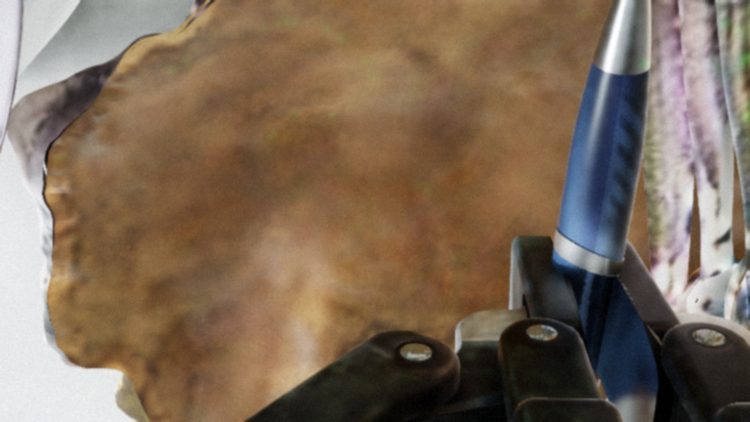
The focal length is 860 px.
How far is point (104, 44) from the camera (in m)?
0.20
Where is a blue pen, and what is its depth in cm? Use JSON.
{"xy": [597, 121], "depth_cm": 12.8}
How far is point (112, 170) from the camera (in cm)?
16.8
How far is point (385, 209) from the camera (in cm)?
19.8
